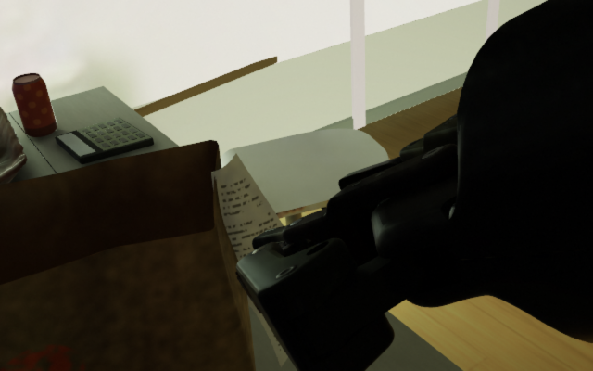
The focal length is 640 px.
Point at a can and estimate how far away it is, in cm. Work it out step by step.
Position in the image: (30, 104)
Edges: (25, 74), (42, 136)
Apparent size = sqrt((42 - 25)^2 + (136 - 74)^2) = 64 px
Real size: about 13.1 cm
Distance = focal length * real size / apparent size = 640 * 13.1 / 64 = 131.0 cm
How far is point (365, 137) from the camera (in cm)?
168.0
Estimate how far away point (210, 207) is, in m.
0.425
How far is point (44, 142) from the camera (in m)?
1.314
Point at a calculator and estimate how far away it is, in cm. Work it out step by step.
Position in the image: (94, 140)
Edges: (65, 150), (139, 130)
Apparent size = sqrt((139 - 65)^2 + (150 - 130)^2) = 77 px
Real size: about 14.8 cm
Distance = focal length * real size / apparent size = 640 * 14.8 / 77 = 123.0 cm
